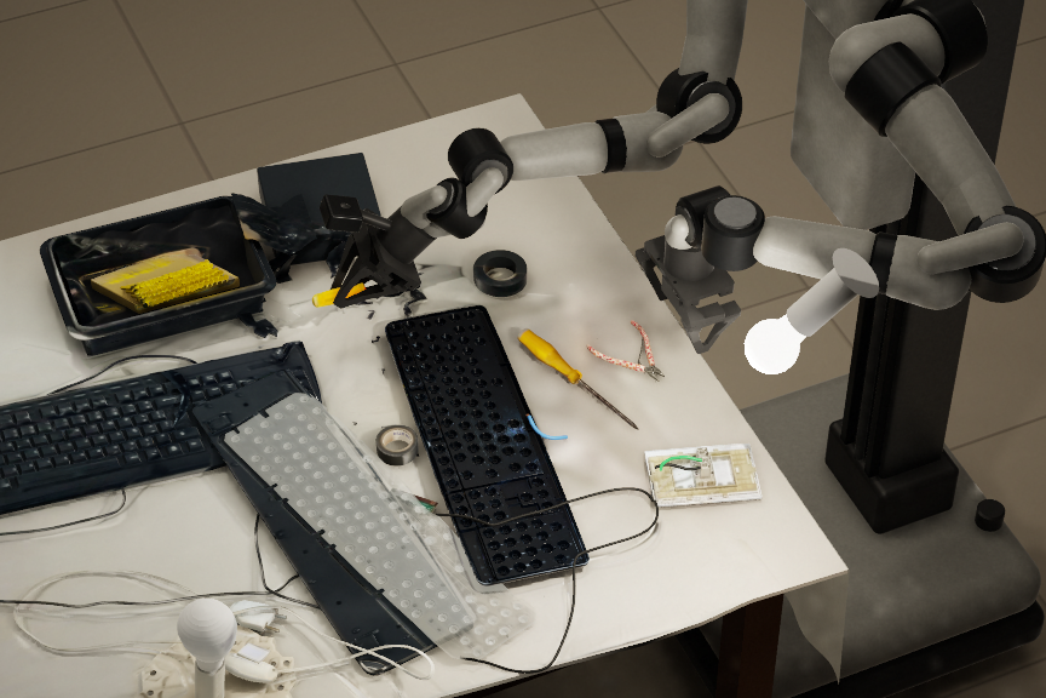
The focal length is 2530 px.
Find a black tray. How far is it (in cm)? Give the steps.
Location: (216, 244)
Opposite edges: (56, 300), (262, 249)
Size in pixels = sqrt((262 - 56)^2 + (300 - 249)^2) = 212 px
Actual size ≈ 25.6 cm
Distance from the camera = focal length * actual size / size in pixels = 2530 * 25.6 / 212 = 305.5 cm
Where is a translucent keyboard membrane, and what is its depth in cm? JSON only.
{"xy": [333, 487], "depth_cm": 288.1}
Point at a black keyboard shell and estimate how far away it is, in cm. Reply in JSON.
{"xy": [467, 428], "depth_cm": 296.4}
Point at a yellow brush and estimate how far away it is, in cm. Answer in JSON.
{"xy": [191, 275], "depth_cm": 307.7}
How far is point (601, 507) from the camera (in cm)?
289.4
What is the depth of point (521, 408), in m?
2.99
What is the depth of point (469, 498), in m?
2.88
